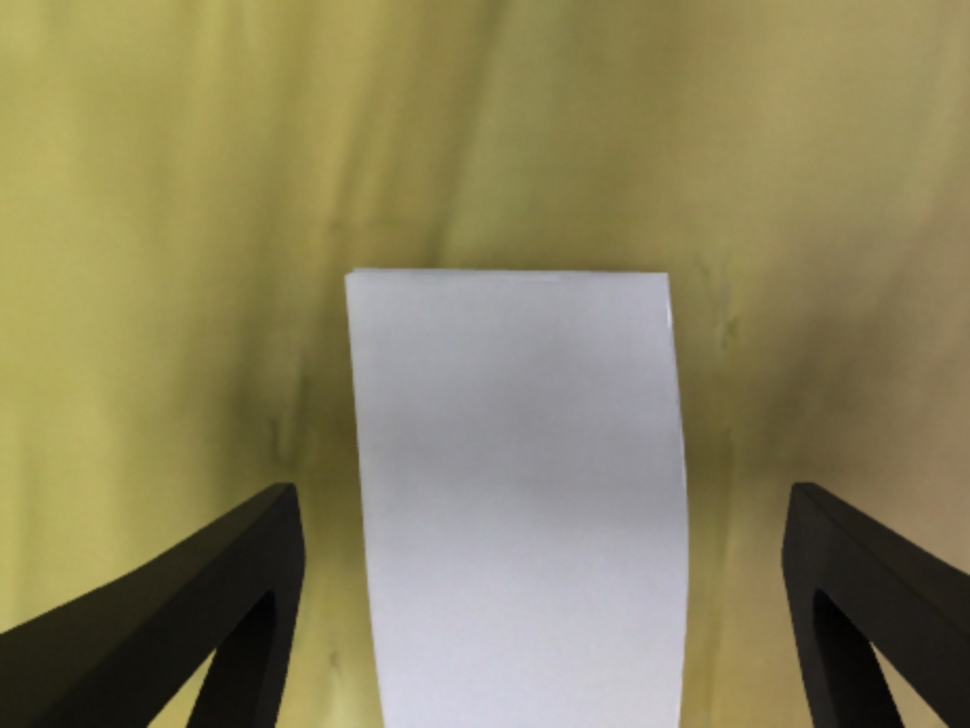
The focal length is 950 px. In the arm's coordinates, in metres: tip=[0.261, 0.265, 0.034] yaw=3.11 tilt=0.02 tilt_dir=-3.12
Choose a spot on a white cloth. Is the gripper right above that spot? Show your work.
White cloth: pixel (528, 378)
Spot straight below the gripper: (540, 436)
Gap right in the picture ~ -0.001 m
Gap up in the picture ~ 0.011 m
Picture right, in the arm's axes = (cos(yaw), sin(yaw)) = (cos(3.11), sin(3.11)) = (-1.000, 0.032)
Picture up, in the arm's axes = (-sin(yaw), cos(yaw)) = (-0.032, -1.000)
Move = gap right * picture right + gap up * picture up = -0.001 * (-1.000, 0.032) + 0.011 * (-0.032, -1.000) = (0.001, -0.011) m
New position = tip + move = (0.261, 0.265) + (0.001, -0.011) = (0.262, 0.254) m
Length of the move = sqrt(0.001**2 + (-0.011)**2) = 0.011 m
Lined up (within 0.02 m)? 0.011 < 0.02, so yes
